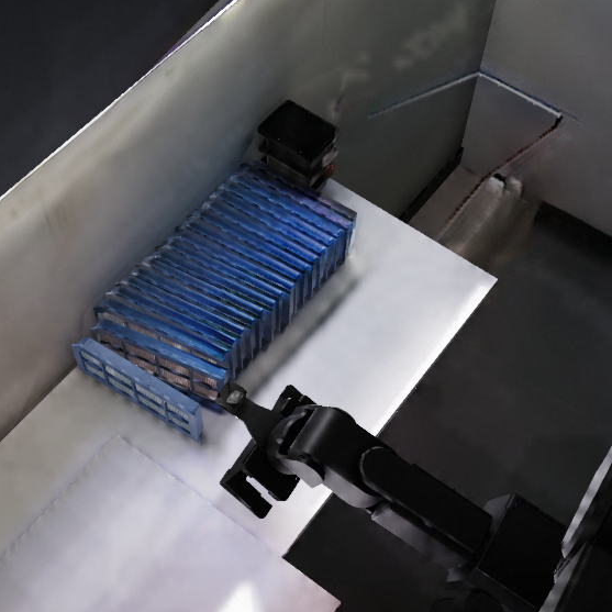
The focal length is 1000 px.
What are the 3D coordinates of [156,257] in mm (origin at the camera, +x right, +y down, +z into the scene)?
(-211, -68, 1410)

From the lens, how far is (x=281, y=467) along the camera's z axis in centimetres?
109.8

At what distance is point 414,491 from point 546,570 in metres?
0.156

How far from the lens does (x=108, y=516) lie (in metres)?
1.290

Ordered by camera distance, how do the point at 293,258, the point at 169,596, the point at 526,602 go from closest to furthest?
1. the point at 526,602
2. the point at 169,596
3. the point at 293,258

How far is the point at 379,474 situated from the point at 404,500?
3.6 cm

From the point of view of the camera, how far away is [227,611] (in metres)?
1.231

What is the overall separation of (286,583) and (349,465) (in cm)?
29.8

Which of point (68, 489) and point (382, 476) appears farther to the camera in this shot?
point (68, 489)

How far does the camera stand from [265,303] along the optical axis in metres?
1.379

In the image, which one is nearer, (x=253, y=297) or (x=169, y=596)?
(x=169, y=596)

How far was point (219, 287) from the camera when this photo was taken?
1387 millimetres

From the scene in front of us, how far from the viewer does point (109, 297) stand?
1392 mm

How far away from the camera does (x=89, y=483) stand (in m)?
1.312

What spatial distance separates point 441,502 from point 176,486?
42.5 centimetres

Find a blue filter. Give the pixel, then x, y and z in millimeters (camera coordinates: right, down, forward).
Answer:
(158, 393), at (-191, 114, 1298)

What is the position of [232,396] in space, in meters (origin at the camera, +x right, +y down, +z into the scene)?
(-0.080, 0.098, 1.084)

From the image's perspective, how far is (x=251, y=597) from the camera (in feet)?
4.071
